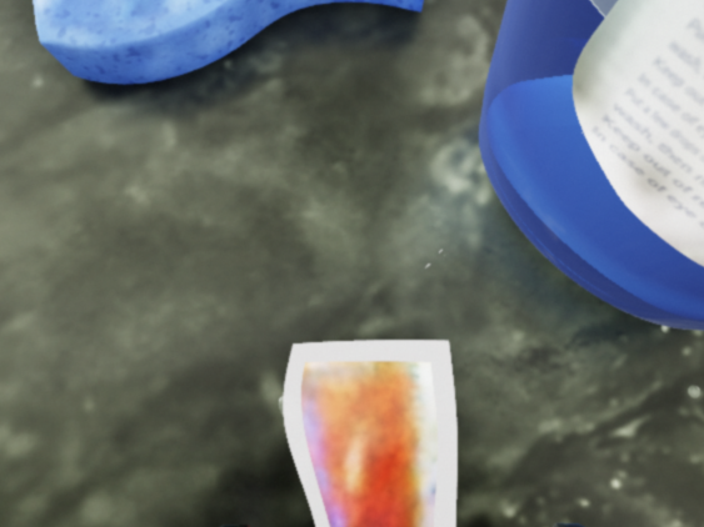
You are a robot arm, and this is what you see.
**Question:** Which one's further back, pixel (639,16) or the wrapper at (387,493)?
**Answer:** My answer is the wrapper at (387,493).

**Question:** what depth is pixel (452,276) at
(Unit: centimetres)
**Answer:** Its depth is about 15.8 cm.

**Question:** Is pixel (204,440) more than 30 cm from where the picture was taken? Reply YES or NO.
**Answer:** NO

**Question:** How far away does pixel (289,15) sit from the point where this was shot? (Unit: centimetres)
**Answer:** Maybe 17.5 cm.

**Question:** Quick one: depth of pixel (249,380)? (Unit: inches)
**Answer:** About 6.0 in.

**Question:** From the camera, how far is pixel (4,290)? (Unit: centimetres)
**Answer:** Around 15.7 cm.

